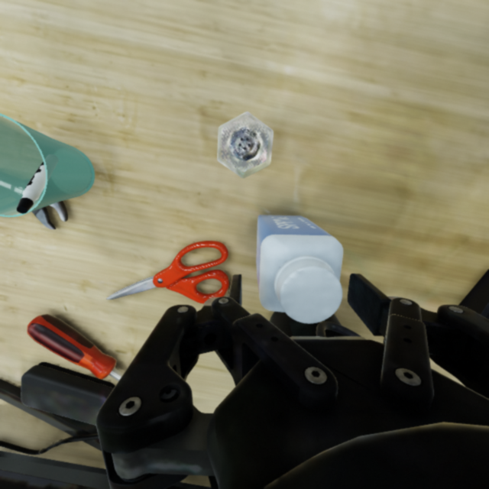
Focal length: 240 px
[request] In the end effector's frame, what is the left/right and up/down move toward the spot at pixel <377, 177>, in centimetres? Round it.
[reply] Aligning the claw with the spot at pixel <377, 177> in the gripper's own frame takes 11 centimetres to the right and 7 centimetres up.
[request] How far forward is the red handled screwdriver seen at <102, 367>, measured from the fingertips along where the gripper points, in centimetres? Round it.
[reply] Roughly 9 centimetres ahead of the tips.
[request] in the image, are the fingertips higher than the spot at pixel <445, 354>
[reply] Yes.
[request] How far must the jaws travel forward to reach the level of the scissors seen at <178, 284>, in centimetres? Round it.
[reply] The scissors seen at <178, 284>: 10 centimetres.
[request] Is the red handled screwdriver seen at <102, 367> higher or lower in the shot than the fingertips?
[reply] The red handled screwdriver seen at <102, 367> is lower in the shot.
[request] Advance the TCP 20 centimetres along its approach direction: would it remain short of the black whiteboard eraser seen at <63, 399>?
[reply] no
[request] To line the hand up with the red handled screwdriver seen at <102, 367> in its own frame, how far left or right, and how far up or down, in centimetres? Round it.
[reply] Aligning the claw with the red handled screwdriver seen at <102, 367> in the gripper frame takes 22 centimetres to the left and 16 centimetres down.
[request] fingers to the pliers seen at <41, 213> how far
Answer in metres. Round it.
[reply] Estimated at 0.29 metres.
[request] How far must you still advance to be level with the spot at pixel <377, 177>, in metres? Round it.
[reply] About 0.11 metres, forward only.
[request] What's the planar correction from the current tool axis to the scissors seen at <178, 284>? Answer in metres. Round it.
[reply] Aligning the claw with the scissors seen at <178, 284> in the gripper's frame takes 0.12 metres to the left and 0.05 metres down.
